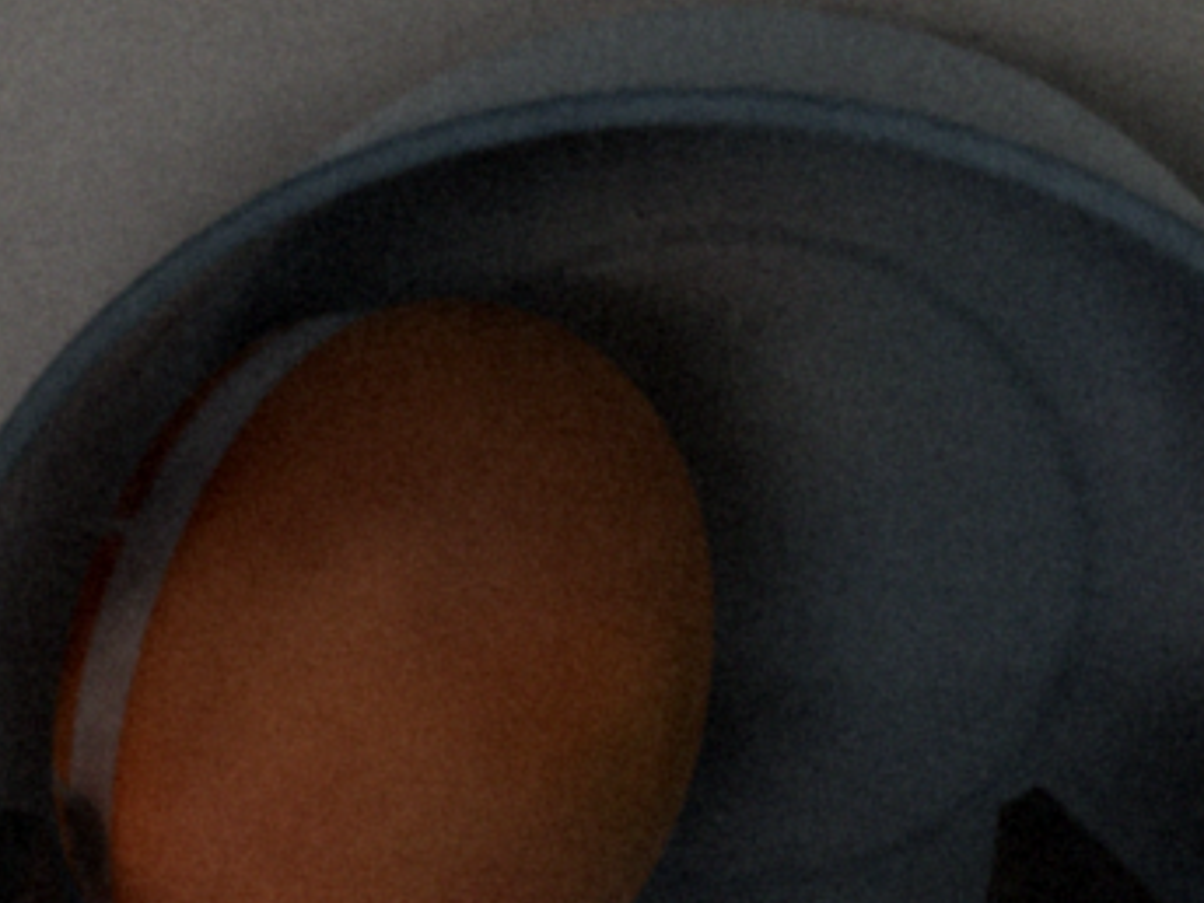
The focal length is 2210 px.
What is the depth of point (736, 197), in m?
0.188
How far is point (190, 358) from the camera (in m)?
0.187
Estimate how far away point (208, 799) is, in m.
0.145
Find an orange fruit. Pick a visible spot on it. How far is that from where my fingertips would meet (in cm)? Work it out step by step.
Where the fingertips would meet: at (515, 818), depth: about 16.3 cm
Orange fruit: at (274, 701), depth: about 14.4 cm
Forward = object depth - fingertip depth = 14.4 - 16.3 = -1.9 cm
Right of the fingertips: about -1.6 cm
Down from the fingertips: about -1.2 cm
Straight-line distance = sqrt(forward^2 + right^2 + down^2) = sqrt((-1.9)^2 + (-1.6)^2 + (-1.2)^2) = 2.8 cm
